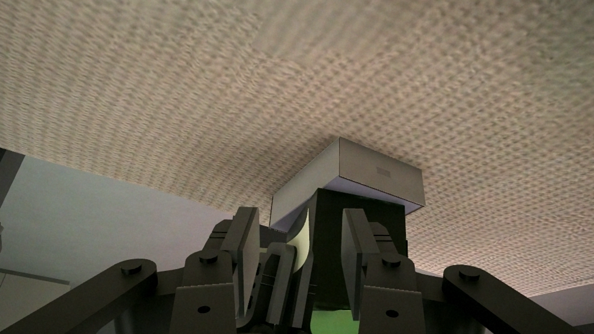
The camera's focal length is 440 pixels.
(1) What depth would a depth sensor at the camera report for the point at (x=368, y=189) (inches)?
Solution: around 14.6in
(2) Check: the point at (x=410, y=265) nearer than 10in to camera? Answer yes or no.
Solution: yes
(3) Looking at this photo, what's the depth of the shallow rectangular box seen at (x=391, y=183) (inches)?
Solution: around 15.0in
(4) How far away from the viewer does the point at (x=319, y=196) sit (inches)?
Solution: around 14.5in
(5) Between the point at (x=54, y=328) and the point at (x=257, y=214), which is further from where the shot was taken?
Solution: the point at (x=257, y=214)
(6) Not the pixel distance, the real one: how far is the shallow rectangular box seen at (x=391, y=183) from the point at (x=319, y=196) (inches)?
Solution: around 2.6in
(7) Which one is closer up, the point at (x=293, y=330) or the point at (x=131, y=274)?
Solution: the point at (x=131, y=274)
